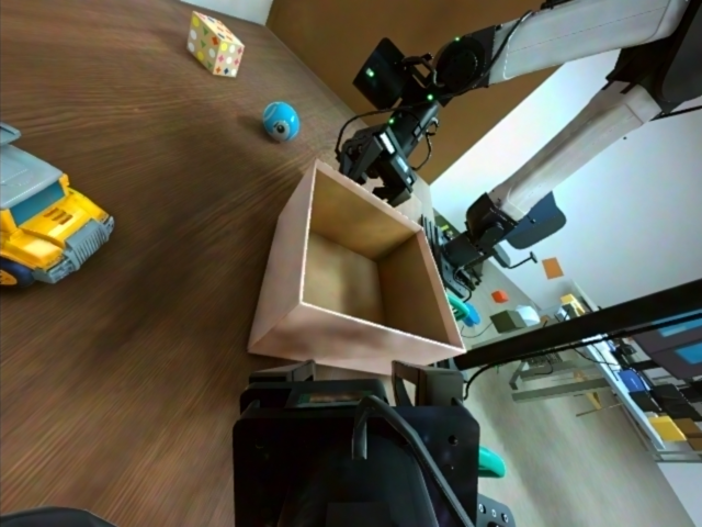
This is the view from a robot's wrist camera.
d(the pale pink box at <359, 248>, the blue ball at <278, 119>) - 25 centimeters
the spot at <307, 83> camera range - 70 centimeters
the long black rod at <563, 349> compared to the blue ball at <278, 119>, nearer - the long black rod
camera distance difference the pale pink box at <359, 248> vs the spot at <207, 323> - 17 centimeters
